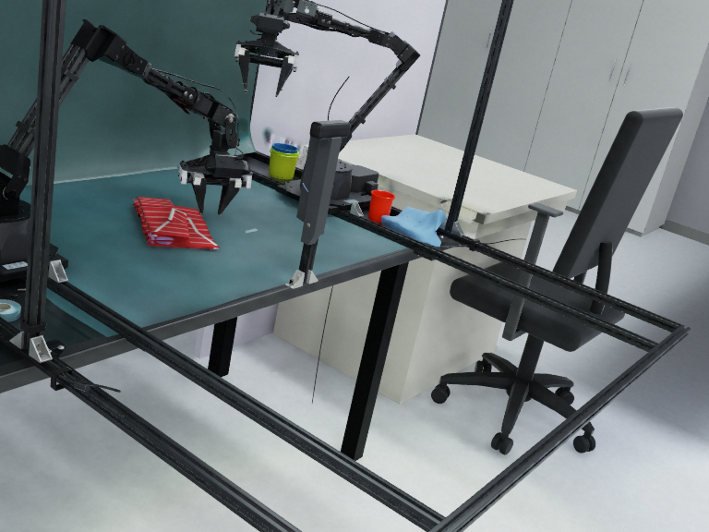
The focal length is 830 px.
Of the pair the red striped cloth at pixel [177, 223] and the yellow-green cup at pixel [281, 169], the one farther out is the yellow-green cup.
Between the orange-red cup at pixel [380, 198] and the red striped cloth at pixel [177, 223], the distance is 2 feet.
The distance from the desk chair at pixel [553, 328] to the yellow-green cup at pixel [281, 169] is 3 feet.
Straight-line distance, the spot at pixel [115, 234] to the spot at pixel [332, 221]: 2 feet.
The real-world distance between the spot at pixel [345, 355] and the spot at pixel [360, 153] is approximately 2 feet.
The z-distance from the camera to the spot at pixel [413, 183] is 9 feet.
